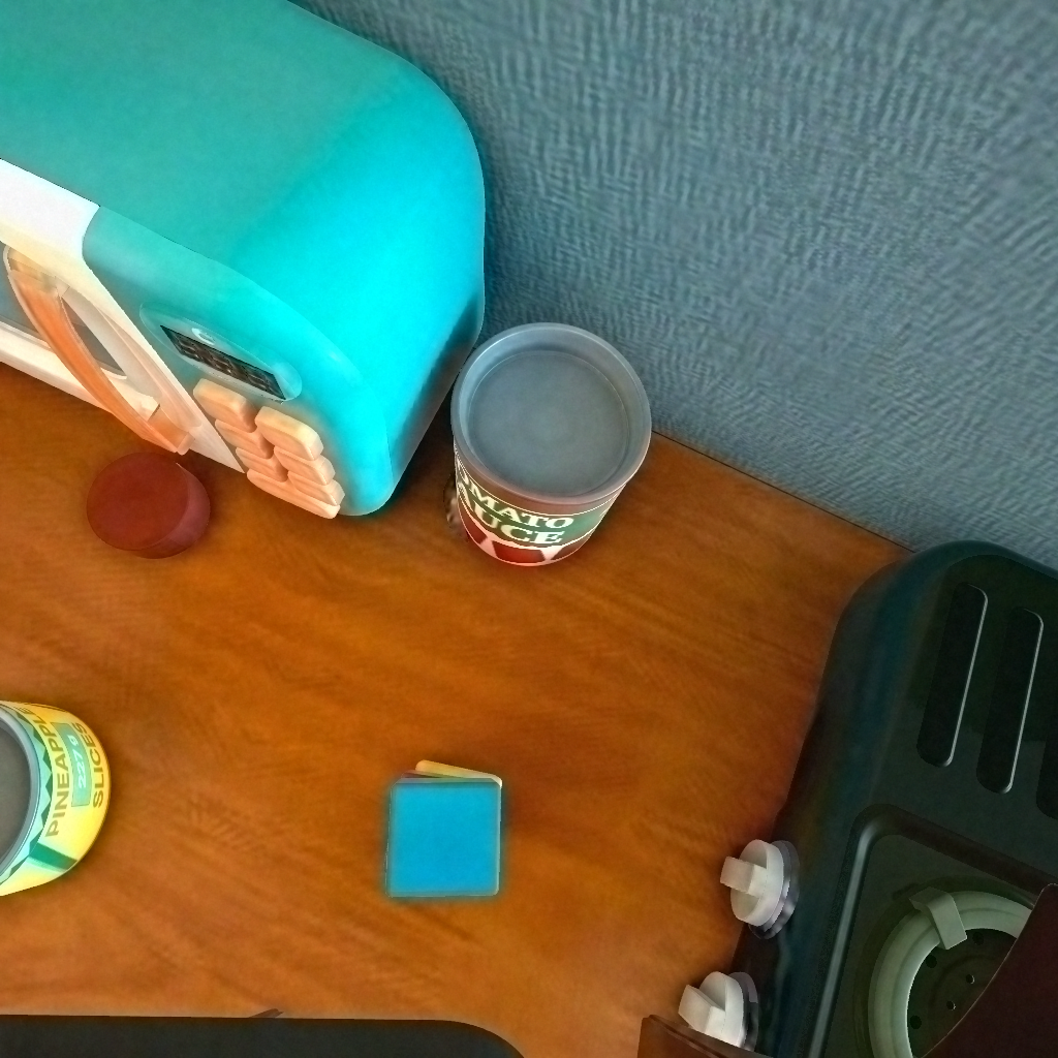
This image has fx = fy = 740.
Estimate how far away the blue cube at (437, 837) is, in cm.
20.0
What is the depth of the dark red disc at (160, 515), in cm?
28.6
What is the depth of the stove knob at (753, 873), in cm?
26.5
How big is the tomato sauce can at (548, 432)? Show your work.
Real size ≈ 9.7 cm
Edge pixels: (538, 564), (558, 323)
Size in the image = √((558 − 538)² + (564 − 323)²) = 242 px
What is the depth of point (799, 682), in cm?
31.6
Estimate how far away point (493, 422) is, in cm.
25.7
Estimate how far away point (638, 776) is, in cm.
29.8
